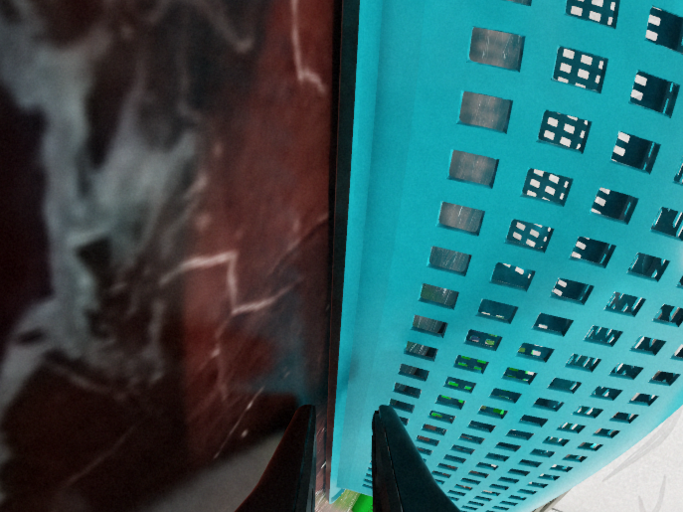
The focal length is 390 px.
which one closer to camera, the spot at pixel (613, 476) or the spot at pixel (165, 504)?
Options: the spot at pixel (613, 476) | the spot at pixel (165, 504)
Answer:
the spot at pixel (165, 504)
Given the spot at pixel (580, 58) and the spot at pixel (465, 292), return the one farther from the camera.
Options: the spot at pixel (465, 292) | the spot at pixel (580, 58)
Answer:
the spot at pixel (580, 58)
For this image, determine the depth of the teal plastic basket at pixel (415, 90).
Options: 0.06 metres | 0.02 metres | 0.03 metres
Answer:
0.06 metres
